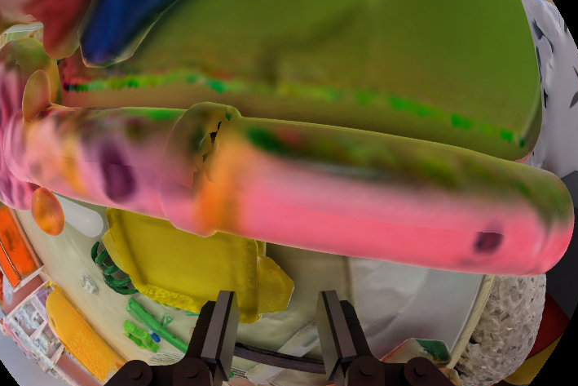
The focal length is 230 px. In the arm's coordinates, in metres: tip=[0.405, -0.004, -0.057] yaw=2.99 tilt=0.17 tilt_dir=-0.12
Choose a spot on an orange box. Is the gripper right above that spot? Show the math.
Orange box: at (33, 269)
Where the gripper would land: (281, 292)
Error right in the picture ≈ -0.373 m
Error up in the picture ≈ -0.103 m, ignoring height (the point only appears above the landing spot because of the viewpoint)
Picture right, in the arm's axes = (cos(yaw), sin(yaw)) = (cos(2.99), sin(2.99)) = (-0.989, 0.151)
Picture up, in the arm's axes = (-sin(yaw), cos(yaw)) = (-0.151, -0.989)
Move = error right × picture right + error up × picture up = -0.373 × (-0.989, 0.151) + (-0.103) × (-0.151, -0.989) = (0.384, 0.046) m
New position = tip + move = (0.405, -0.004) + (0.384, 0.046) = (0.789, 0.042) m
Distance to move = √(0.384² + 0.046²) = 0.387 m
Lined up (within 0.02 m)? 0.387 ≥ 0.02, so no
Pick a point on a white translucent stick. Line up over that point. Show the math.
White translucent stick: at (73, 217)
Where the gripper would land: (281, 292)
Error right in the picture ≈ -0.146 m
Error up in the picture ≈ 0.024 m
Picture right, in the arm's axes = (cos(yaw), sin(yaw)) = (cos(2.99), sin(2.99)) = (-0.989, 0.151)
Picture up, in the arm's axes = (-sin(yaw), cos(yaw)) = (-0.151, -0.989)
Move = error right × picture right + error up × picture up = -0.146 × (-0.989, 0.151) + 0.024 × (-0.151, -0.989) = (0.141, -0.046) m
New position = tip + move = (0.405, -0.004) + (0.141, -0.046) = (0.546, -0.050) m
Distance to move = √(0.141² + (-0.046)²) = 0.148 m
Lined up already (within 0.02 m)? 0.148 ≥ 0.02, so no
